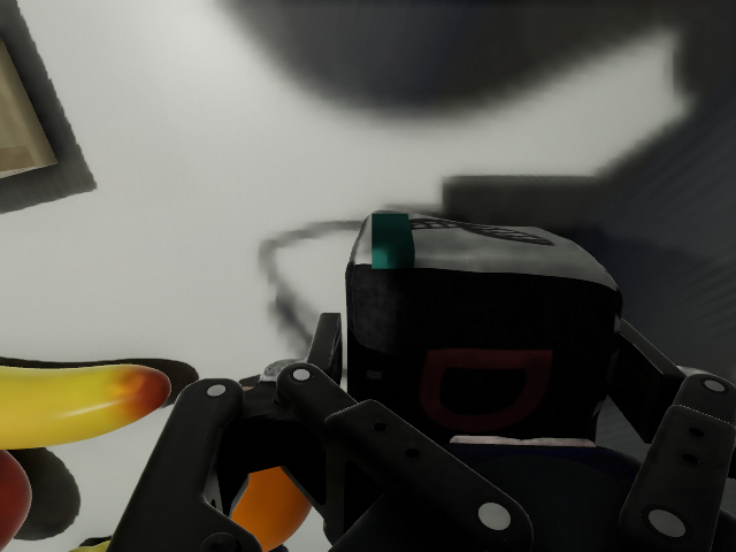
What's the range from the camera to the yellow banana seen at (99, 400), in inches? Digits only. 8
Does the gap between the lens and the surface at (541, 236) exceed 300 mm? no
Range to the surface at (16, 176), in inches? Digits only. 8
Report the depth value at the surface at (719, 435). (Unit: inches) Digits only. 4
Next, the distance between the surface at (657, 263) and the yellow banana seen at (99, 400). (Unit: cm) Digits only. 25
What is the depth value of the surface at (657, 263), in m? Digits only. 0.22
